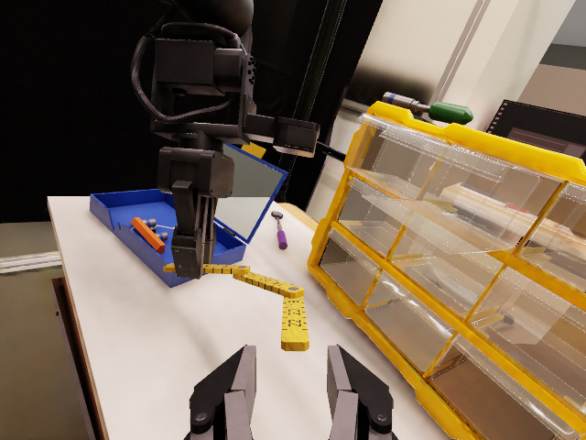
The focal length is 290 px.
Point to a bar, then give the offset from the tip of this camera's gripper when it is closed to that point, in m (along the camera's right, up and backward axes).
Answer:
(149, 235), offset (-0.233, 0.058, -0.312)

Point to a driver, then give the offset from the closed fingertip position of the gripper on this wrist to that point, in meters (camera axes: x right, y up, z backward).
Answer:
(448, 115), offset (0.210, 0.222, -0.230)

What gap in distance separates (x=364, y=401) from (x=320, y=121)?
194.4 cm

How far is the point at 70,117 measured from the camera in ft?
4.134

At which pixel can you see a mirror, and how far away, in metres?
[280, 236], 0.618 metres

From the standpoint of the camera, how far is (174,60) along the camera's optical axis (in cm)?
29.1

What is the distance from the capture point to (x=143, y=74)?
1357 mm

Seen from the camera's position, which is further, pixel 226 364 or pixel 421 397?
pixel 421 397

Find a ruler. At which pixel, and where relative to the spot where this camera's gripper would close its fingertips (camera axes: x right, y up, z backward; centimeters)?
[294, 313], offset (0.2, 0.9, -6.4)

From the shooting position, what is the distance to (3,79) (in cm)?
108.3

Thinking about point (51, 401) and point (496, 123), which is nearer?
point (51, 401)

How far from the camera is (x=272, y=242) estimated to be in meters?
0.620

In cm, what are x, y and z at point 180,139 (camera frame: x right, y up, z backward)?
(-11.7, 8.4, -30.4)

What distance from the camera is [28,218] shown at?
134.1cm

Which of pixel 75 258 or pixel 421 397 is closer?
pixel 421 397

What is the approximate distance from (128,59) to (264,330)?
1.421 m

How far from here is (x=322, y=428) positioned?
0.298m

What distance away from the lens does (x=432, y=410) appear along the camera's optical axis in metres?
0.349

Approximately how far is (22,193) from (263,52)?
1.437m

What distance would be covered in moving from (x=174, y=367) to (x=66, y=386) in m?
0.779

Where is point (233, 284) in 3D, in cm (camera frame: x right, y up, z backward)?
(-9.4, -10.1, -45.7)
